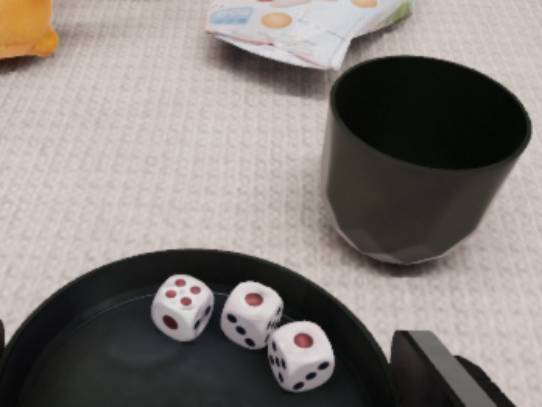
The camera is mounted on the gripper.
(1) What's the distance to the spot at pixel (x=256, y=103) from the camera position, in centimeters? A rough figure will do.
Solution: About 38cm
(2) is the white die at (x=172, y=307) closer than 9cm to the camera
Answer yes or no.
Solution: No
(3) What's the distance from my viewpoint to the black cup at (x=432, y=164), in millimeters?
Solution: About 328mm
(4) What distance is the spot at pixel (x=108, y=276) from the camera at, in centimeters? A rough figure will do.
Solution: About 16cm
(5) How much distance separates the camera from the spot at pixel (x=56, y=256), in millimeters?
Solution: About 286mm
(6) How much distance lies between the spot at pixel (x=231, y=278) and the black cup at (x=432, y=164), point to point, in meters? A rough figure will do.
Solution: About 0.18m
